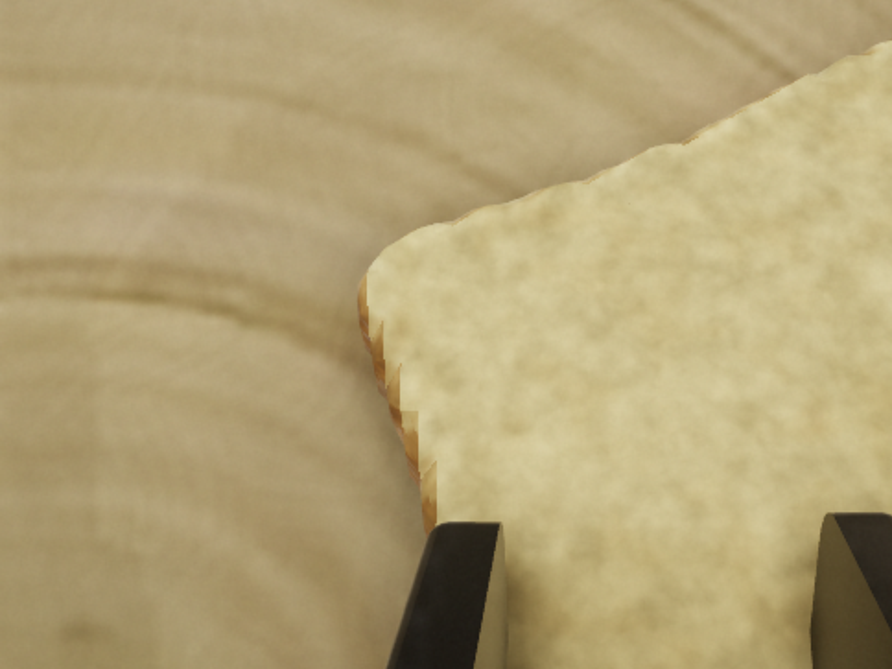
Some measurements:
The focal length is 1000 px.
How much more must the gripper move forward for its fingers to be level with the surface at (848, 199)?
A: 34 mm
B: 70 mm
C: 145 mm
D: 300 mm
=> A
What would it take, sideways and vertically, for the arm to point at the surface at (478, 225)?
A: left 19 mm, up 29 mm
B: left 19 mm, down 29 mm
=> A
vertical offset of the surface at (848, 199) from the tool axis in the gripper's frame?
A: down 32 mm
B: up 32 mm
=> B
Which way to the surface at (0, 529) from the tool tip, left or right?
A: right
B: left
=> B
Estimate the camera's range to the surface at (478, 225).
A: 885 mm
B: 109 mm
C: 219 mm
D: 440 mm
=> B
In the direction the gripper is pointing, how far off is the surface at (0, 529)?
A: 23 mm
B: 42 mm
=> A
